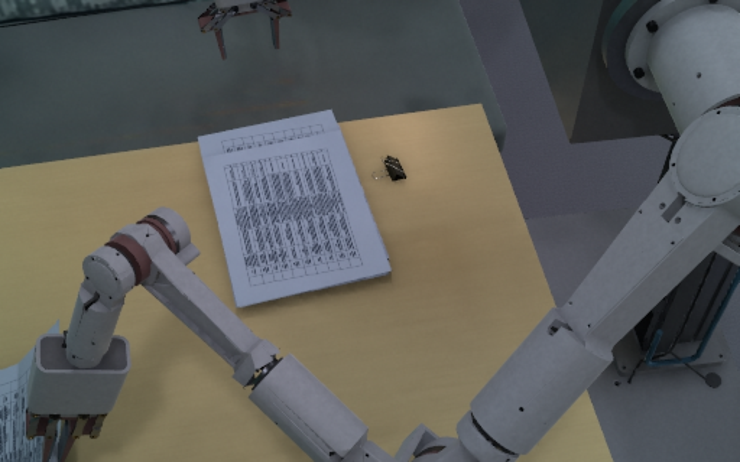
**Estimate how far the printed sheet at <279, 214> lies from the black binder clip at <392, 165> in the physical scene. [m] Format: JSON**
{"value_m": 0.19}

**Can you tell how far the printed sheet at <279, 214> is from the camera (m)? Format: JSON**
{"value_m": 1.40}

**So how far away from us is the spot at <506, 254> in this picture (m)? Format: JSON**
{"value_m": 1.38}

